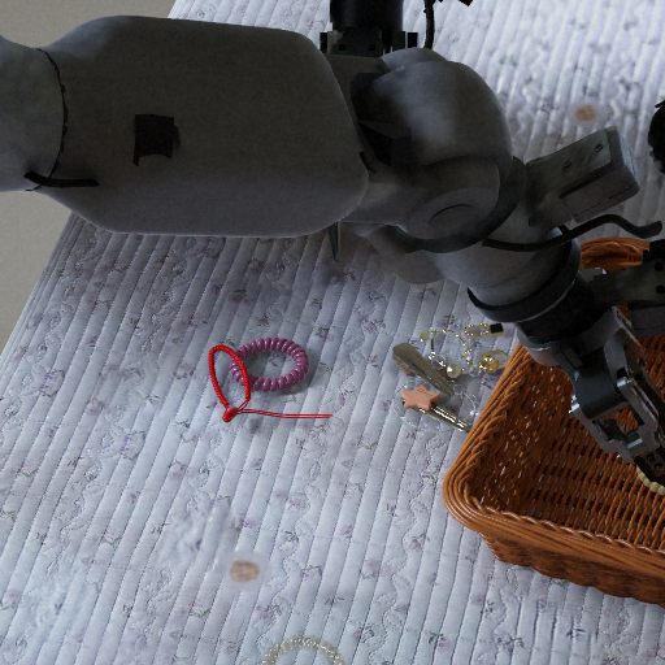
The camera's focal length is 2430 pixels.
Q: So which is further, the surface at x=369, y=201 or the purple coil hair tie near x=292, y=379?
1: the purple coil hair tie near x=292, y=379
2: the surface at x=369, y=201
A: 1: the purple coil hair tie near x=292, y=379
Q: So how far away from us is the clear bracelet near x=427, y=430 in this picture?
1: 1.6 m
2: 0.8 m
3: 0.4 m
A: 1: 1.6 m
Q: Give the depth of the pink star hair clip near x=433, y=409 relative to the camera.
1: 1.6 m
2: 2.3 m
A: 1: 1.6 m
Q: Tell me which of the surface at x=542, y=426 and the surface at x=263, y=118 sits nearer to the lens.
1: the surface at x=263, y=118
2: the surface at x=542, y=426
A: 1: the surface at x=263, y=118
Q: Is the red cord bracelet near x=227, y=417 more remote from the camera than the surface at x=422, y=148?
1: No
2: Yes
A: 2: Yes
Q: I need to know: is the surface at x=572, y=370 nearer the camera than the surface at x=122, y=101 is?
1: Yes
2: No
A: 2: No
